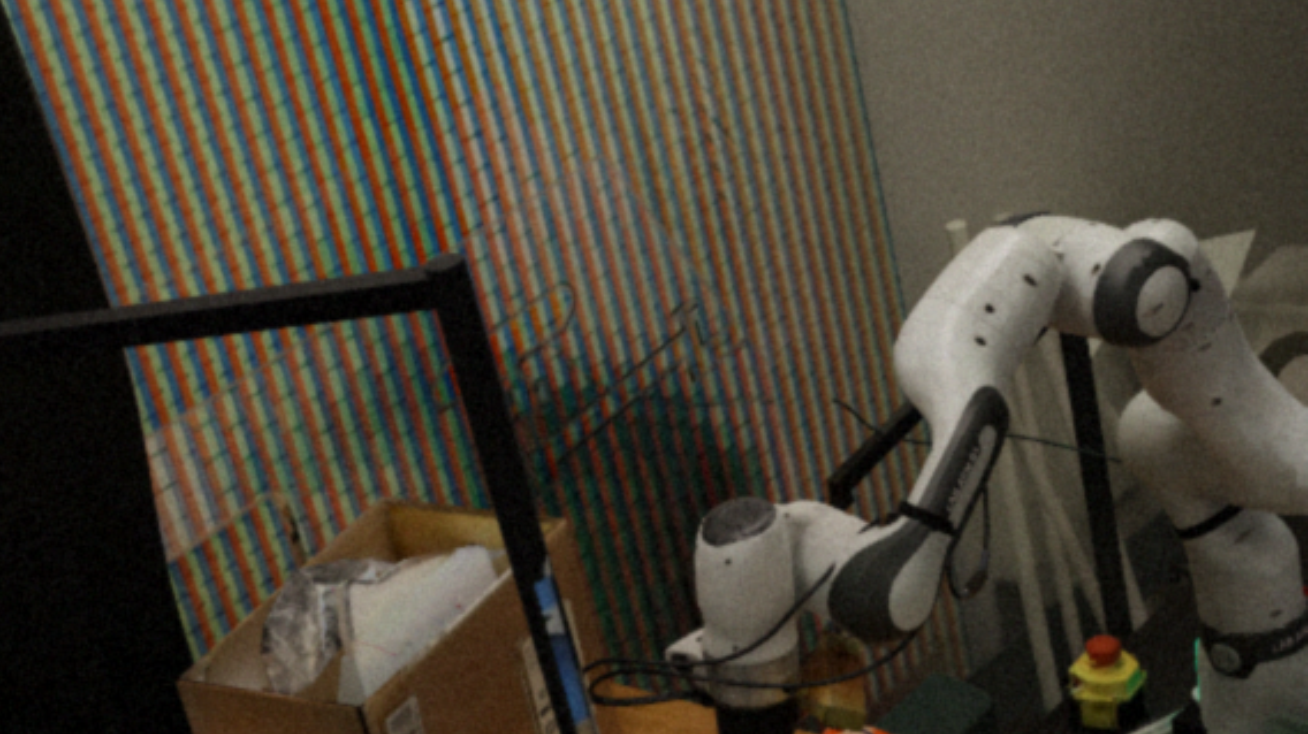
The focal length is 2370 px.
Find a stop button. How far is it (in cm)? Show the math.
Location: (1115, 707)
Edges: (1075, 661), (1137, 723)
Size in pixels = √((1137 − 1075)² + (723 − 661)²) = 88 px
Real size ≈ 9.8 cm
Distance = focal length × real size / size in pixels = 2370 × 9.8 / 88 = 263.9 cm
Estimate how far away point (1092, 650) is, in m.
2.73
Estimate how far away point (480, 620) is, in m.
2.47
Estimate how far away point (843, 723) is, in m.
2.14
